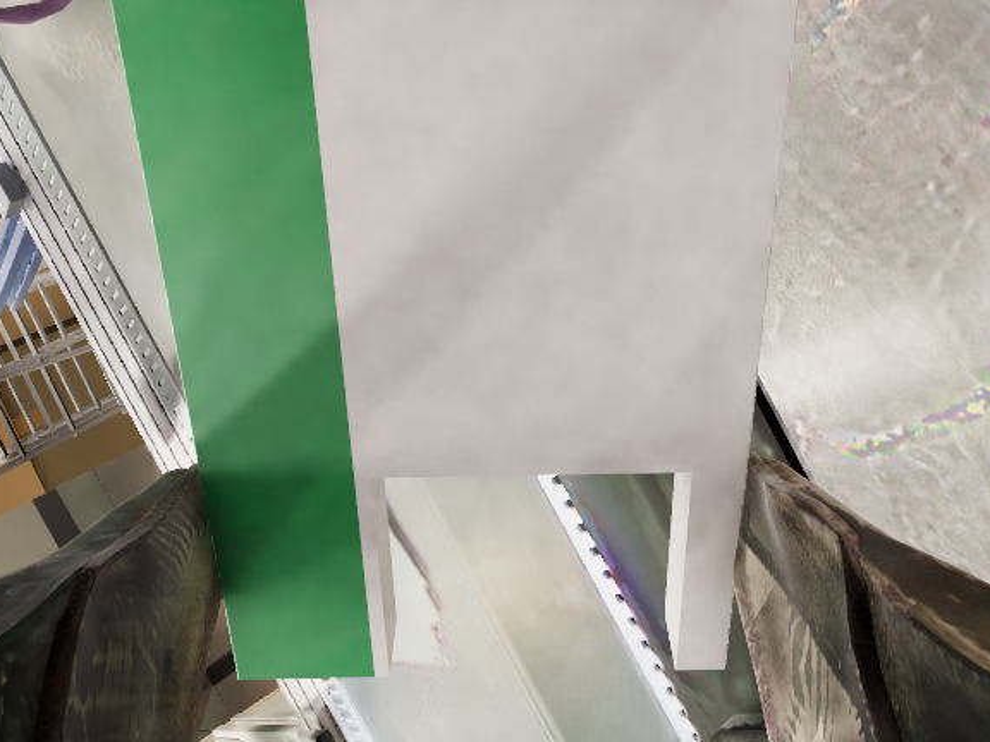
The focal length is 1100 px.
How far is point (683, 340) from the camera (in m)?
0.128
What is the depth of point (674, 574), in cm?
15.4
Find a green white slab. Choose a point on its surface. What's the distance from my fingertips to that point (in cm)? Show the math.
Where the fingertips would meet: at (478, 438), depth ≈ 14.3 cm
Green white slab: at (507, 255), depth ≈ 12.2 cm
Forward = object depth − fingertip depth = 12.2 − 14.3 = -2.1 cm
Right of the fingertips ≈ 0.4 cm
Down from the fingertips ≈ -2.2 cm
Total distance = √(forward² + right² + down²) = √((-2.1)² + 0.4² + (-2.2)²) = 3.1 cm
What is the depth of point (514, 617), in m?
0.522
